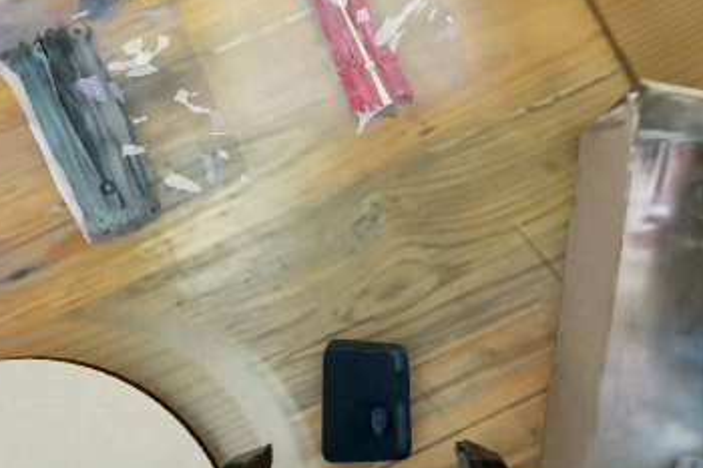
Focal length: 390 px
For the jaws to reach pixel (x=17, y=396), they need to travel 0.171 m to the left, 0.001 m up and 0.037 m forward.
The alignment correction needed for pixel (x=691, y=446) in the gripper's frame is 0.172 m to the right and 0.037 m down.
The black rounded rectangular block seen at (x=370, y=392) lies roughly 0.048 m from the fingertips.
